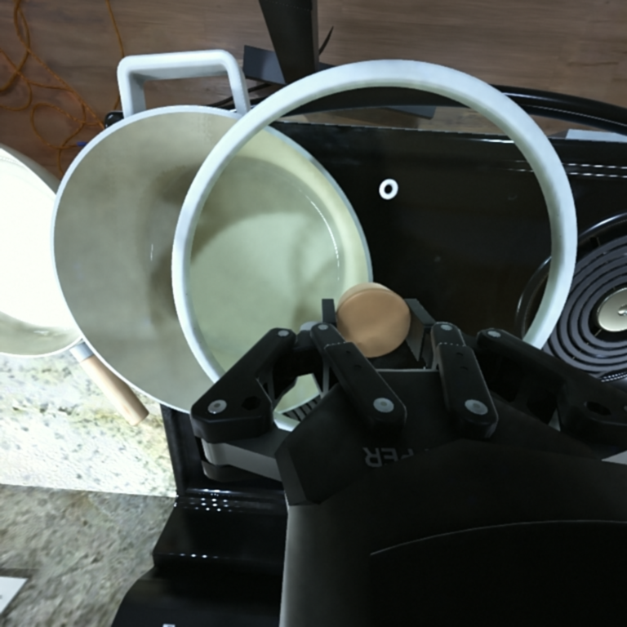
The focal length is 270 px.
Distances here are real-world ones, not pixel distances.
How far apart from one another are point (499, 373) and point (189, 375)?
272 mm

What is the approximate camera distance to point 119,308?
262 millimetres

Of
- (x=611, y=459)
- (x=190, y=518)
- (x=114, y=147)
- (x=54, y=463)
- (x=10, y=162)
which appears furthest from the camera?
(x=54, y=463)

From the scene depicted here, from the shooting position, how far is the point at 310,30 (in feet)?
1.920

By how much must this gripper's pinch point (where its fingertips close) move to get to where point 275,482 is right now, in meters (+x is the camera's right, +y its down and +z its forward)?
(-0.099, 0.292, 0.292)

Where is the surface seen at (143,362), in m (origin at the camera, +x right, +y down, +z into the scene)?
(-0.166, 0.047, 0.264)

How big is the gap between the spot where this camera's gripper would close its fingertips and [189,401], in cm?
19.8

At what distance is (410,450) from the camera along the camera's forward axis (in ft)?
0.228

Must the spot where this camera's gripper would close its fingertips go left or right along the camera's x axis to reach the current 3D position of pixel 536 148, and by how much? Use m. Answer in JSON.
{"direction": "right", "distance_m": 0.077}

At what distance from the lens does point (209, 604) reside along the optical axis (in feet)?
1.140

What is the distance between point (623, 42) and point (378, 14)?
32.62 inches

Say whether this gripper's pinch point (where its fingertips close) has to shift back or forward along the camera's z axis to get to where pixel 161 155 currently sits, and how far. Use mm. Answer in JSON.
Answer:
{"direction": "forward", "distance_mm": 44}

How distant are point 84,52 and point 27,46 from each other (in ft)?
0.641

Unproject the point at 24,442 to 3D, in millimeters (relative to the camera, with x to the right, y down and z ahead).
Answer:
(-570, 253, 534)

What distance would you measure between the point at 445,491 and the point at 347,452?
3.4 cm

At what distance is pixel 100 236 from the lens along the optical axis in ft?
0.766

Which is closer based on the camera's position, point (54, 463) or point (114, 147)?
point (114, 147)

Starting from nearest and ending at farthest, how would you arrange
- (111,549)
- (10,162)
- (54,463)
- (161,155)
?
(161,155), (10,162), (111,549), (54,463)

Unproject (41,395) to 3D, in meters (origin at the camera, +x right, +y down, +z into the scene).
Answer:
(-0.490, 0.148, 0.488)

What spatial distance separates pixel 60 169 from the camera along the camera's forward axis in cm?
111.1

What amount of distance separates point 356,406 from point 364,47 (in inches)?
50.68

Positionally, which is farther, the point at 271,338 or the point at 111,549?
the point at 111,549

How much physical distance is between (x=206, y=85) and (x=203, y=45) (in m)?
0.113

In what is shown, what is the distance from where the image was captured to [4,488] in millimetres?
579

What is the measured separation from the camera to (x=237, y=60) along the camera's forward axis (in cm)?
96.1

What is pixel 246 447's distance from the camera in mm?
78
